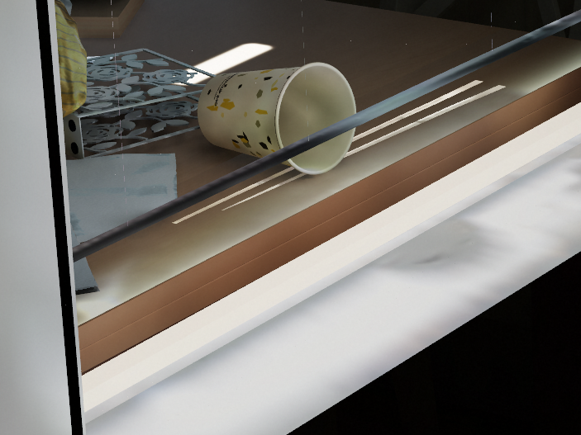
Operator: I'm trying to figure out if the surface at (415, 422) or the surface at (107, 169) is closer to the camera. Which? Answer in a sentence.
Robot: Comparing the surface at (415, 422) and the surface at (107, 169), the smaller distance from the camera belongs to the surface at (107, 169).
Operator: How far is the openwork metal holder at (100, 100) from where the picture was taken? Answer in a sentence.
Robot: From the lens, the openwork metal holder at (100, 100) is about 250 cm away.
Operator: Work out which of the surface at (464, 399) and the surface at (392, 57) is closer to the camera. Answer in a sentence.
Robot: Of the surface at (392, 57) and the surface at (464, 399), the one nearer the lens is the surface at (392, 57).
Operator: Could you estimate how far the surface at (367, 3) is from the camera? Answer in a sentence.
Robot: The estimated depth of the surface at (367, 3) from the camera is 371 cm.
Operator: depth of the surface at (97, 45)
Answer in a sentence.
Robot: The camera sees the surface at (97, 45) at a depth of 279 cm.
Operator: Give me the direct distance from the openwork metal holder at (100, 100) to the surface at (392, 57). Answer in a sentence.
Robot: The distance from the openwork metal holder at (100, 100) to the surface at (392, 57) is 33 cm.
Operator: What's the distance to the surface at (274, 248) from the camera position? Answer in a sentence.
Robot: From the viewpoint of this photo, the surface at (274, 248) is 233 cm away.
